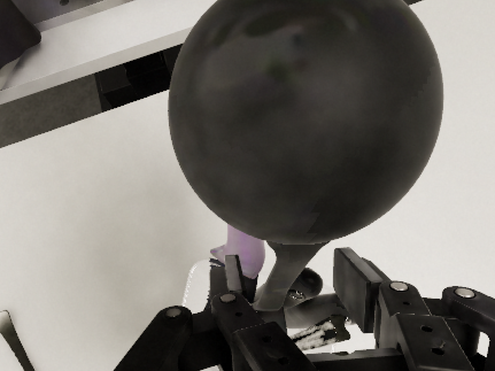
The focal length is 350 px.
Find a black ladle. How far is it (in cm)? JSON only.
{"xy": [253, 99], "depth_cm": 9.2}
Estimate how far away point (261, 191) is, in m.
0.102
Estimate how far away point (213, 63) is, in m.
0.098
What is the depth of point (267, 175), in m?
0.098
